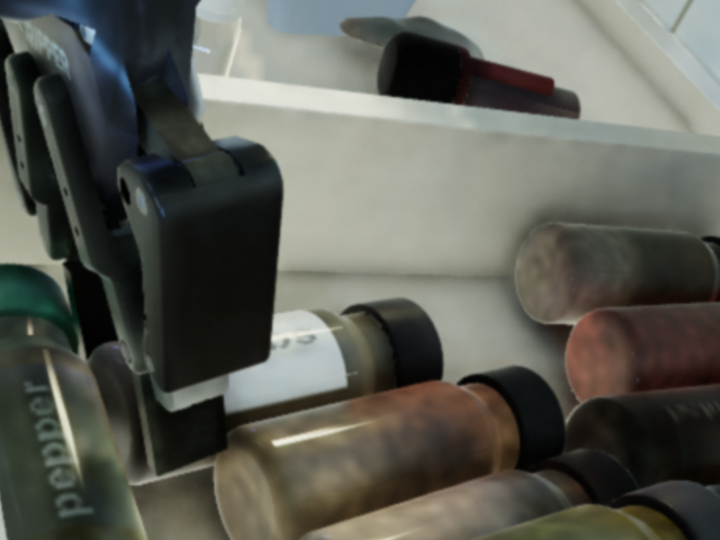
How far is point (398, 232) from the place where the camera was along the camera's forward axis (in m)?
0.417

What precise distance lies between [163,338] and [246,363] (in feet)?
0.084

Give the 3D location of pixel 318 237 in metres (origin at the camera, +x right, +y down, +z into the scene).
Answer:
(-0.016, -0.012, 0.403)

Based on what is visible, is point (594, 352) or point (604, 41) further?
point (604, 41)

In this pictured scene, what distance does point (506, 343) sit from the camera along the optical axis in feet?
1.389

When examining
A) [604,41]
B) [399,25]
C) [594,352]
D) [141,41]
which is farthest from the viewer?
[604,41]

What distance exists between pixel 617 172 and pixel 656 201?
3.4cm

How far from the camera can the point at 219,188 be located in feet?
0.669

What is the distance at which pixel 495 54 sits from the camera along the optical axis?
25.17 inches

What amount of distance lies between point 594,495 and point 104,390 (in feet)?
0.489

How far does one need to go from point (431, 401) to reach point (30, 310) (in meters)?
0.120

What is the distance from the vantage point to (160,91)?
0.223 meters

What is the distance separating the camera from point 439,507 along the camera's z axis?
0.285 metres

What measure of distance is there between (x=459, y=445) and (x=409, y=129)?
0.126 m

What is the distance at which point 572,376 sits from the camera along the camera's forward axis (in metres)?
0.408

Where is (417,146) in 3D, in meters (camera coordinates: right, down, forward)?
(0.021, -0.045, 0.389)

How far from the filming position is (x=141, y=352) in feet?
0.817

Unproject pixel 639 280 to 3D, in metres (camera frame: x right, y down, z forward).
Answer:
(0.115, 0.005, 0.427)

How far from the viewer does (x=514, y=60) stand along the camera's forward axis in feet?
2.106

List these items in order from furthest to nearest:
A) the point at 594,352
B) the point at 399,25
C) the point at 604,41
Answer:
1. the point at 604,41
2. the point at 399,25
3. the point at 594,352

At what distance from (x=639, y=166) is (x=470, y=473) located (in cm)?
18.6

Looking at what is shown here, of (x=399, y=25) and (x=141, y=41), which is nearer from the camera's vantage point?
(x=141, y=41)

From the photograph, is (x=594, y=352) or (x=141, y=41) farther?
(x=594, y=352)
